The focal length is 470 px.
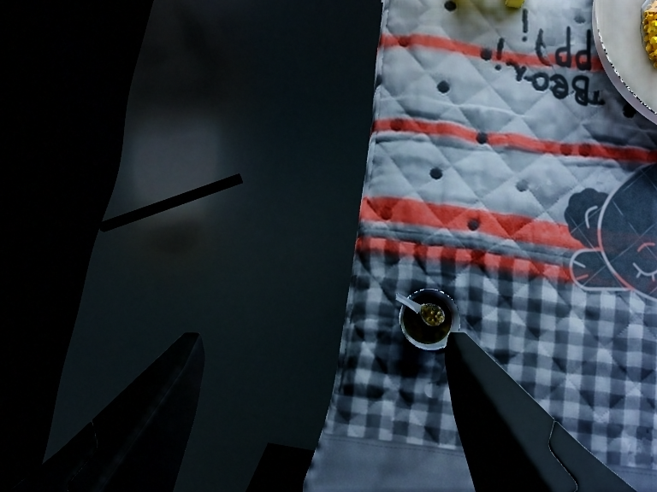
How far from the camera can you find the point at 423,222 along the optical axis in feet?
1.124

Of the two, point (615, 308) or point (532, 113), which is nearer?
point (615, 308)

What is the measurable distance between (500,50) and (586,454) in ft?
1.153

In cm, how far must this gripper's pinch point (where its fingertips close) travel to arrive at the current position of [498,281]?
24.4

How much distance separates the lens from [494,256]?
0.339 metres

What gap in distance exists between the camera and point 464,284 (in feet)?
1.101

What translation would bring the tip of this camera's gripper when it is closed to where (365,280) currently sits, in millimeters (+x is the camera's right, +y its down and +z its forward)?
(28, -2, 210)

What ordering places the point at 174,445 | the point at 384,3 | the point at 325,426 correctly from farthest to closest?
the point at 384,3 > the point at 325,426 > the point at 174,445

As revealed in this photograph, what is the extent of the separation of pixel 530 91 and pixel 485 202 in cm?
9.7

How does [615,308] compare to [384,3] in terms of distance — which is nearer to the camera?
[615,308]

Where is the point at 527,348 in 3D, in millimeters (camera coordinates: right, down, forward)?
(141, 72, 329)

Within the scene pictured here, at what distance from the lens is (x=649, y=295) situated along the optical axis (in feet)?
1.101

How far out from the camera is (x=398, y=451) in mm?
316

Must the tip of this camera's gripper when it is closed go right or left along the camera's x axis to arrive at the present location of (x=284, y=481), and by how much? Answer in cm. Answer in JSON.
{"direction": "left", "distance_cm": 7.9}

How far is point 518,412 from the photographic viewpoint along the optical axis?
9.4 cm

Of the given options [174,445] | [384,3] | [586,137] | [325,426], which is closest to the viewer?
[174,445]

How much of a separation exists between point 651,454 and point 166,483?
1.138 ft

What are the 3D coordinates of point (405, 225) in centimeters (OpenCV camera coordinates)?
(5.7, -1.5, 34.2)

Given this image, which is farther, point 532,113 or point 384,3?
point 384,3

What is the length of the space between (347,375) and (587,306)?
0.587 feet

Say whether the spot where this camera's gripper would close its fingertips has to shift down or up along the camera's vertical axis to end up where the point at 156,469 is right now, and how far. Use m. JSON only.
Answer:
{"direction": "down", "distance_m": 0.020}

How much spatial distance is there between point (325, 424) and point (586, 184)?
26.1 cm

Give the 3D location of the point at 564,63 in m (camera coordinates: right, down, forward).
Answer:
(0.184, -0.143, 0.364)

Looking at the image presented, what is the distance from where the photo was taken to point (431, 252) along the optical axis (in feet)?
1.113

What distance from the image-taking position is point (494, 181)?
348 millimetres

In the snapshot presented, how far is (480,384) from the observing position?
0.102m

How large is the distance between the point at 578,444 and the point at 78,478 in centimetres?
8.9
